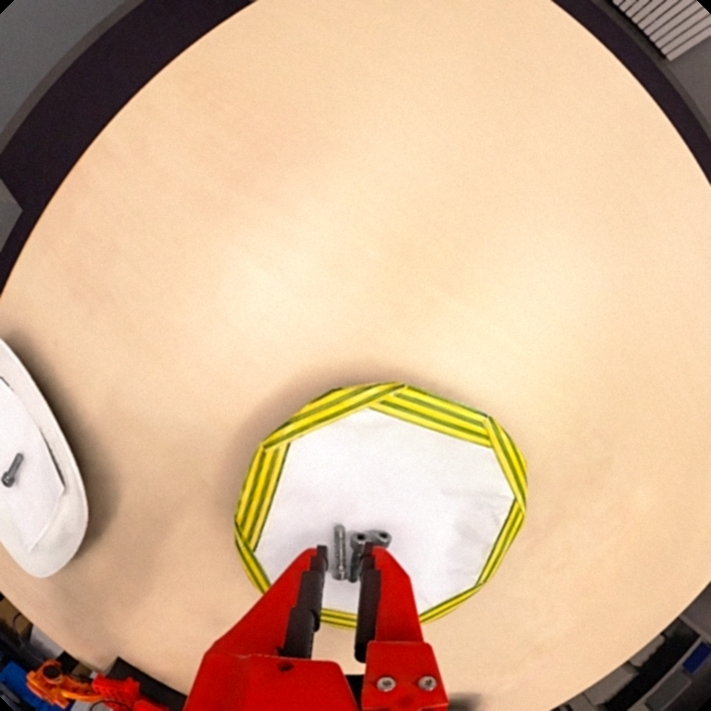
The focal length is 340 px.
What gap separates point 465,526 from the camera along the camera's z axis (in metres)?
0.162

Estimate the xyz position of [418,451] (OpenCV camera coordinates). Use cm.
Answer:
(3.0, 4.5, 15.4)

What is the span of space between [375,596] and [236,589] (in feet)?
0.394

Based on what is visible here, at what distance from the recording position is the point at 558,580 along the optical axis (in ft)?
0.621

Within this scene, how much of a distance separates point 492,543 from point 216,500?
149 millimetres

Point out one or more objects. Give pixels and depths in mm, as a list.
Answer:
- white plate (40,562): 124 mm
- short grey bolt (342,568): 150 mm

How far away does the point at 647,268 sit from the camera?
17.6 cm

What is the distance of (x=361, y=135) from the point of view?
6.00 inches

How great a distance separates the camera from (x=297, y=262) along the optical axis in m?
0.155

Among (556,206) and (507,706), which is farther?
(507,706)

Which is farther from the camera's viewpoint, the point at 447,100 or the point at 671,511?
the point at 671,511

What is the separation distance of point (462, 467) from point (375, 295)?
93mm

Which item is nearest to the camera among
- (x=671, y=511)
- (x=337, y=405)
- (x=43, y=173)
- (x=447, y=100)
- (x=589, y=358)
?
(x=337, y=405)

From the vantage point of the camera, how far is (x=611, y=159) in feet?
0.550

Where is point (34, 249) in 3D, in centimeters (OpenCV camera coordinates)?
(-20.0, -6.6, 13.7)

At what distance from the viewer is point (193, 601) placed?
163 millimetres

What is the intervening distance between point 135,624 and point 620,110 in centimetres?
56.1

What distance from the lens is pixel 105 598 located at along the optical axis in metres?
0.157
